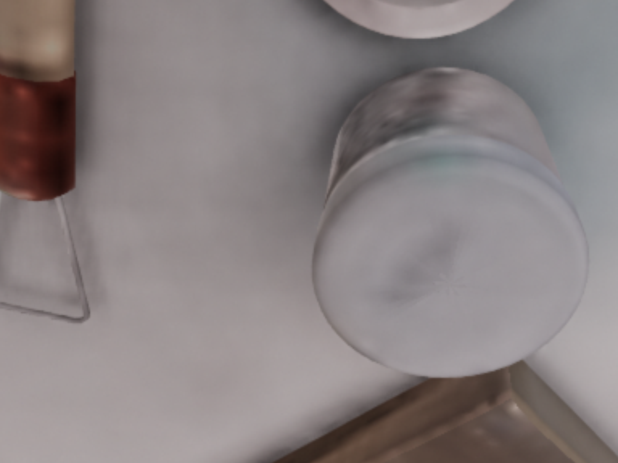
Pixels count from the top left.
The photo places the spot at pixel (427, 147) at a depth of 0.130 m.
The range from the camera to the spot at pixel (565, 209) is 0.127 m.
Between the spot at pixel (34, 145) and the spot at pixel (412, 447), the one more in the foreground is the spot at pixel (34, 145).
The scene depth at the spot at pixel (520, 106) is 0.159 m.
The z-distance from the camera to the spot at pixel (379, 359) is 0.155 m.
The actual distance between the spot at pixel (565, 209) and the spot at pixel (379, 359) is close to 0.057 m.
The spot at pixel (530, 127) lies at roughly 0.151 m from the camera.
